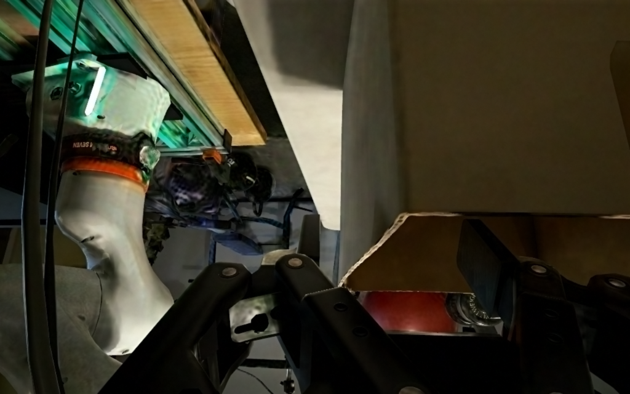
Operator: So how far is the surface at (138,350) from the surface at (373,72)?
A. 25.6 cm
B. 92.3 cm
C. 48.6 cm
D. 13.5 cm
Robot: D. 13.5 cm
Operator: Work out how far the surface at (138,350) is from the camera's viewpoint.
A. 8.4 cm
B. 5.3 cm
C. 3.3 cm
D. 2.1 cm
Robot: A. 8.4 cm
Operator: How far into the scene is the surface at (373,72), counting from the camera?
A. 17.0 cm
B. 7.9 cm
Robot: A. 17.0 cm
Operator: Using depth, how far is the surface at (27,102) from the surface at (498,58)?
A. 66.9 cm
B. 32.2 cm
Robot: A. 66.9 cm
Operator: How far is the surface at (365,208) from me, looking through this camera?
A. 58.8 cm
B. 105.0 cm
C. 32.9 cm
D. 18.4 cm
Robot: D. 18.4 cm
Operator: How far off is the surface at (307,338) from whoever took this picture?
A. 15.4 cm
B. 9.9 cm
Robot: B. 9.9 cm
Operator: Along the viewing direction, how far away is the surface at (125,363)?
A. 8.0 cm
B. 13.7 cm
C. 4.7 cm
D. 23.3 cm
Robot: A. 8.0 cm
